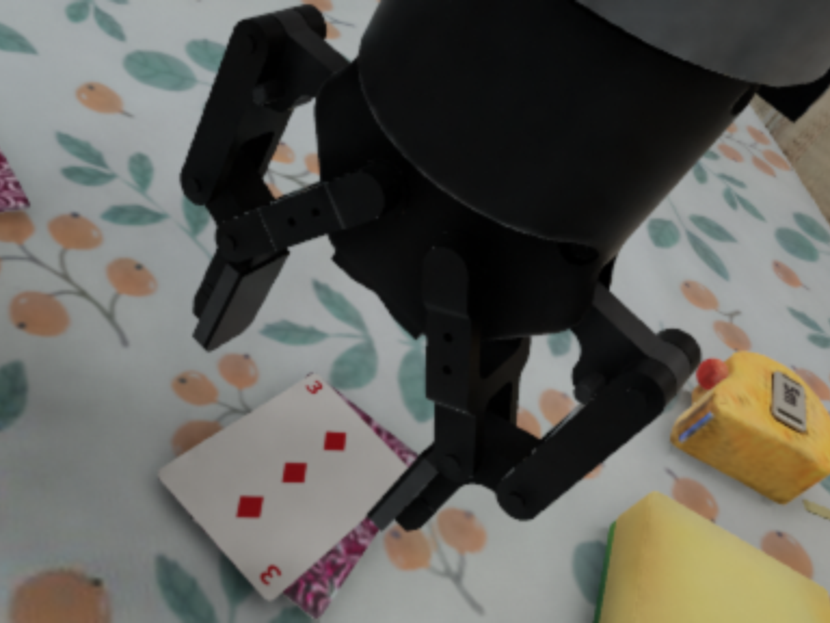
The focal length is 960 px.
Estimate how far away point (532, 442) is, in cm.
25.1
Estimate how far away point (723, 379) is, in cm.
45.4
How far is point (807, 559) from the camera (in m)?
0.434
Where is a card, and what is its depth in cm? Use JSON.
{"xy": [286, 492], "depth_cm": 33.8}
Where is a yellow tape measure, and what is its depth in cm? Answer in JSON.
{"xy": [742, 429], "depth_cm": 42.9}
